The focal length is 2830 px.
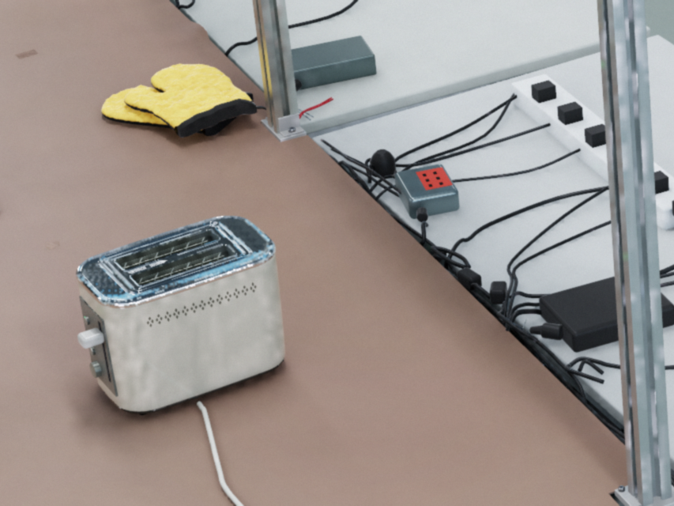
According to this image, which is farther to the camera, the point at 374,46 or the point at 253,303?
the point at 374,46

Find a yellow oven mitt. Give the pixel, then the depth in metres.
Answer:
(201, 88), 4.449 metres

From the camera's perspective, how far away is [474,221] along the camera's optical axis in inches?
160.20

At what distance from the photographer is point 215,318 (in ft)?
11.952

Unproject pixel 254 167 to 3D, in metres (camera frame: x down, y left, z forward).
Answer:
(-0.130, 0.124, 4.277)

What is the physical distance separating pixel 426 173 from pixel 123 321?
2.320 feet

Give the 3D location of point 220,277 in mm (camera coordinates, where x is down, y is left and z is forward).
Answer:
(32, 150, 3620)

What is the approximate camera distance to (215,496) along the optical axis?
11.464 feet

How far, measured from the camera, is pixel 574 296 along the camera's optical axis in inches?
149.13

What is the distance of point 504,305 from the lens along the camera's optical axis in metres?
3.824

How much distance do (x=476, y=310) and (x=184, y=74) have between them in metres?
0.877

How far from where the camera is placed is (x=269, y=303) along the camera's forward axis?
3678 millimetres

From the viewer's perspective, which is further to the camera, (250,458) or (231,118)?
(231,118)

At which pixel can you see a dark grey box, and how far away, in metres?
(314, 59), 4.527 metres

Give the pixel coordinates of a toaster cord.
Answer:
(205, 415)

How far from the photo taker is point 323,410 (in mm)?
3644

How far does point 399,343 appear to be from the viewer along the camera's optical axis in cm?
377.3

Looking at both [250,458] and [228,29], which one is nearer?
[250,458]

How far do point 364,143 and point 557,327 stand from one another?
2.298ft

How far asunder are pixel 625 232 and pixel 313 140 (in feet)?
4.041
